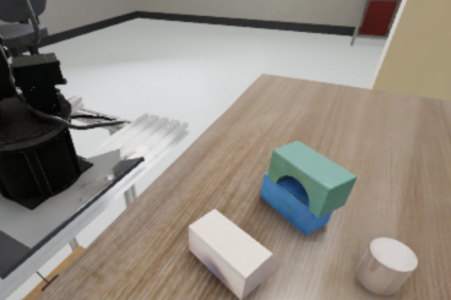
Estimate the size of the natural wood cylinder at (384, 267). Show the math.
True span ~ 4.1 cm
Opposite edges: (370, 290), (401, 242)
Apparent span = sqrt((401 - 370)**2 + (290 - 242)**2) = 57 px
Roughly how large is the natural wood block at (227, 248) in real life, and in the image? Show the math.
True span ~ 6.6 cm
Opposite edges: (197, 220), (261, 281)
Apparent span = sqrt((261 - 197)**2 + (281 - 220)**2) = 88 px
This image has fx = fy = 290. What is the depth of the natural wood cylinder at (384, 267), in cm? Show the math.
Distance from the camera = focal length * true span / apparent span = 290 * 4.1 / 57 = 20.9 cm
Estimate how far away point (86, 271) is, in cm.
23.2
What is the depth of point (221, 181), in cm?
31.3
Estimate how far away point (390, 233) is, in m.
0.252
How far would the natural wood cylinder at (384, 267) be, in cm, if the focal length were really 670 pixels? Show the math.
Distance from the camera = focal length * true span / apparent span = 670 * 4.1 / 57 = 48.2 cm
